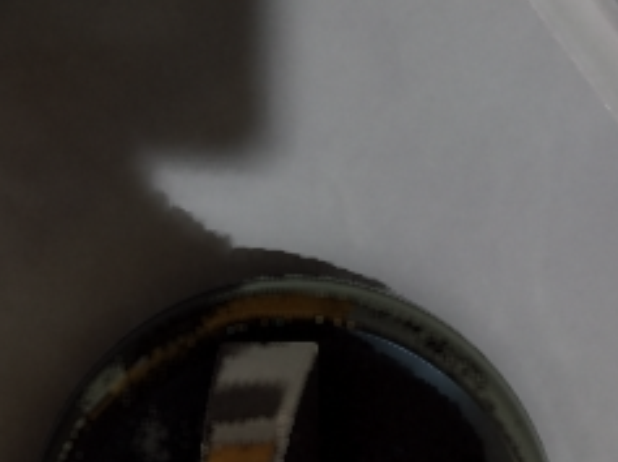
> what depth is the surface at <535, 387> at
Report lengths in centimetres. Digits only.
10.7
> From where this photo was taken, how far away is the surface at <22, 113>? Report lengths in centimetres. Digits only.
10.6
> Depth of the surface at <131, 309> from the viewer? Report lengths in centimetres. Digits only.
10.7
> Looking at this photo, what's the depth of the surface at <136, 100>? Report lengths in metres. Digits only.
0.105
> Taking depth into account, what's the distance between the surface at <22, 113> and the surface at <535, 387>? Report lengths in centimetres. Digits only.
6.9
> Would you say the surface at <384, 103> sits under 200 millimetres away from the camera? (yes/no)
yes
